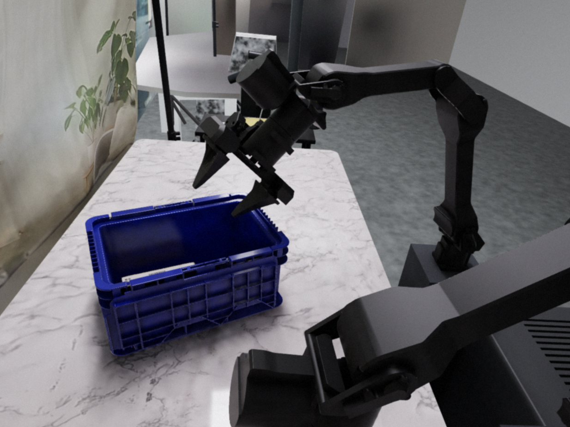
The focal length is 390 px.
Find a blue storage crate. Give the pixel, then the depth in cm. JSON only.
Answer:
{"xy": [203, 236], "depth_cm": 77.4}

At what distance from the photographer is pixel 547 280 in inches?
10.69

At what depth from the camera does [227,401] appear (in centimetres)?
56.1

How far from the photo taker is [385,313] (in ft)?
0.999

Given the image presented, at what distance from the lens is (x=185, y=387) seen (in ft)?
1.882

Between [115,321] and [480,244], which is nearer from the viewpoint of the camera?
[115,321]

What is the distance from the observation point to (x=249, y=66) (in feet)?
1.846

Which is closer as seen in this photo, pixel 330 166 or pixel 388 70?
pixel 388 70

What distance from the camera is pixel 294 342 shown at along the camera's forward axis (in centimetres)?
66.0

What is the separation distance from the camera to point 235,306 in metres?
0.637

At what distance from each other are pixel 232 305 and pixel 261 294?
0.050 metres

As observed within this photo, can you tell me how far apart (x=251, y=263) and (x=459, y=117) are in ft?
1.364

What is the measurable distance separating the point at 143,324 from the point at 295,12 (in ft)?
4.642

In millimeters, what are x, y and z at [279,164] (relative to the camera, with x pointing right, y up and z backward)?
(-19, 160, -1270)

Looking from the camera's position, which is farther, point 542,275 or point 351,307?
point 351,307

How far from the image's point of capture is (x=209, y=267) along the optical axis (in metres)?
0.589

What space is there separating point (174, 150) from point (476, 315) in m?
1.168

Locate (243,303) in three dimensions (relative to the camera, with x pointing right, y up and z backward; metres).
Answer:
(-0.067, -0.146, -0.638)
